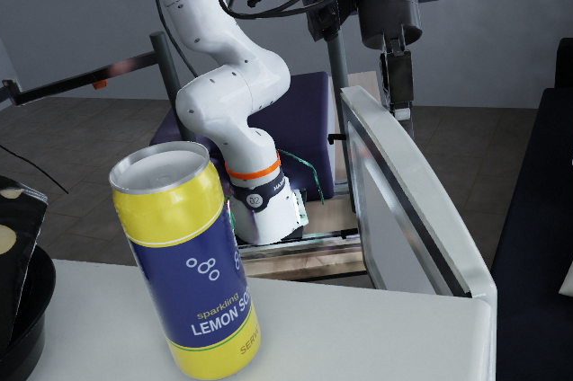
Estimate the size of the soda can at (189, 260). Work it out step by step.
Real span ~ 15.0 cm
Edges: (151, 145), (228, 377)
Apparent span = sqrt((228 - 151)**2 + (377 - 145)**2) = 244 px
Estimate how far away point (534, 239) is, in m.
1.701
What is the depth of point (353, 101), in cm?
72.5
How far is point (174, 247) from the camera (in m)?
0.317
